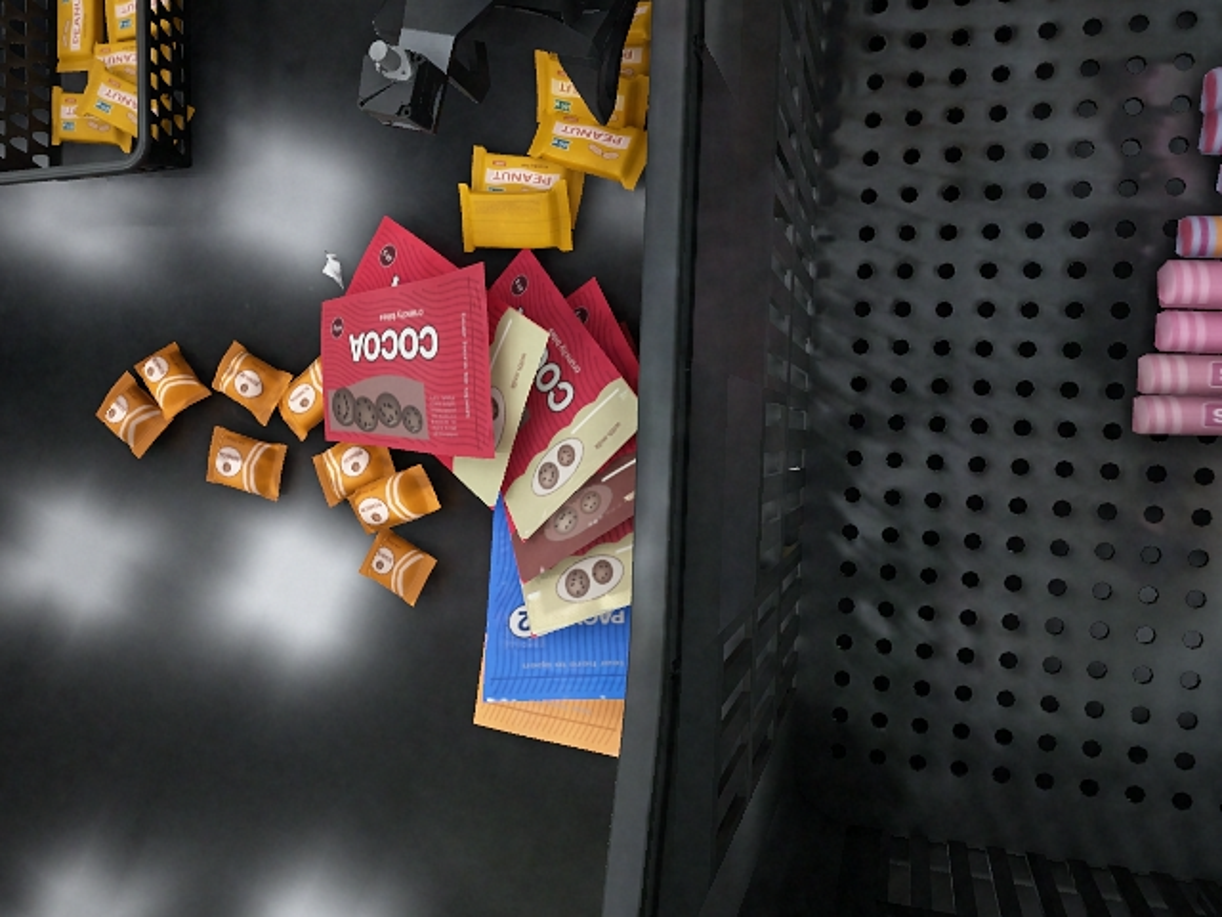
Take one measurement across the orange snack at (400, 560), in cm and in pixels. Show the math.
Physical size ≈ 3.1 cm
Edge pixels: (384, 586), (411, 544)
Size in pixels = √((411 - 384)² + (586 - 544)²) = 50 px
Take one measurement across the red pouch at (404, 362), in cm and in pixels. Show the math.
Physical size ≈ 9.9 cm
Edge pixels: (401, 284), (409, 450)
Size in pixels = √((409 - 401)² + (450 - 284)²) = 166 px
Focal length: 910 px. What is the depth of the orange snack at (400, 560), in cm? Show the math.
Distance from the camera = focal length × physical size / size in pixels = 910 × 3.1 / 50 = 56.4 cm
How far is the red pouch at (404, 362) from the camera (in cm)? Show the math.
Distance from the camera = focal length × physical size / size in pixels = 910 × 9.9 / 166 = 54.3 cm
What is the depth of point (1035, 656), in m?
0.479
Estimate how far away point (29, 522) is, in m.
0.698
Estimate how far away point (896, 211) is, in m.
0.495
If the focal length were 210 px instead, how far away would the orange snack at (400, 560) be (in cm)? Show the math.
Distance from the camera = focal length × physical size / size in pixels = 210 × 3.1 / 50 = 13.0 cm
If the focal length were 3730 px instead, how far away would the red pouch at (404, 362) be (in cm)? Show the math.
Distance from the camera = focal length × physical size / size in pixels = 3730 × 9.9 / 166 = 222.5 cm
